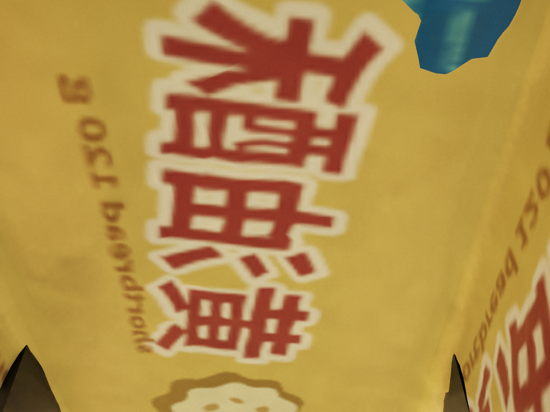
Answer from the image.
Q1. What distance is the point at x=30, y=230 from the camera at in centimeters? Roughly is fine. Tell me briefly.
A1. Estimated at 7 centimetres.

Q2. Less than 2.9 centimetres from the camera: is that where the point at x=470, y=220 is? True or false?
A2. False

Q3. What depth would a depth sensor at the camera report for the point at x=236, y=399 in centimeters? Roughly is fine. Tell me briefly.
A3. Roughly 10 centimetres from the viewpoint.

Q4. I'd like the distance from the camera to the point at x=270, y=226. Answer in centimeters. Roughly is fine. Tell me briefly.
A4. Close to 7 centimetres.

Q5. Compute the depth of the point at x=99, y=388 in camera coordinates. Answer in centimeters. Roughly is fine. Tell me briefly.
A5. It's 9 centimetres away.

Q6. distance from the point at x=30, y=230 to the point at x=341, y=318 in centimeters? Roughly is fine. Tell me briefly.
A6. Looks like 4 centimetres.

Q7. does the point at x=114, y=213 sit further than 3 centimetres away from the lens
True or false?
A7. True

